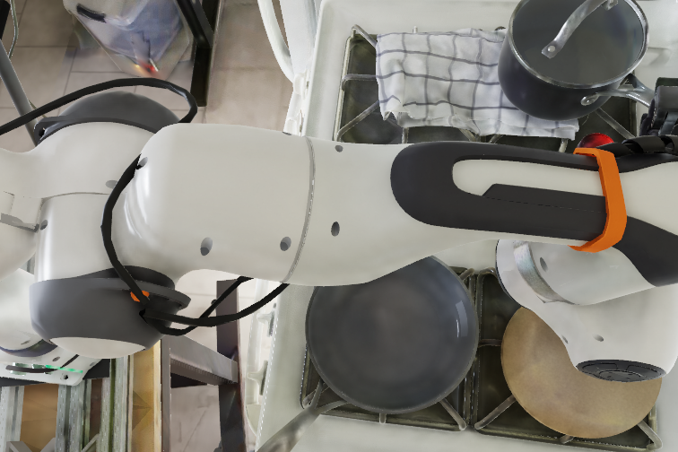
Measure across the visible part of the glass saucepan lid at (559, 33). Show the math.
True size ≈ 17.1 cm
Endpoints: (507, 33), (649, 33)
Apparent size = 649 - 507 = 142 px
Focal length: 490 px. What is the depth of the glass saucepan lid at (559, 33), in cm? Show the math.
Depth = focal length · true size / apparent size = 490 · 17.1 / 142 = 59.0 cm
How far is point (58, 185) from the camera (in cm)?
35.7
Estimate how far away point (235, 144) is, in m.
0.31
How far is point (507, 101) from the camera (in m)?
0.70
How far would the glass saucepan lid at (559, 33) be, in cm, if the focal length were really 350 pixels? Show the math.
Depth = focal length · true size / apparent size = 350 · 17.1 / 142 = 42.1 cm
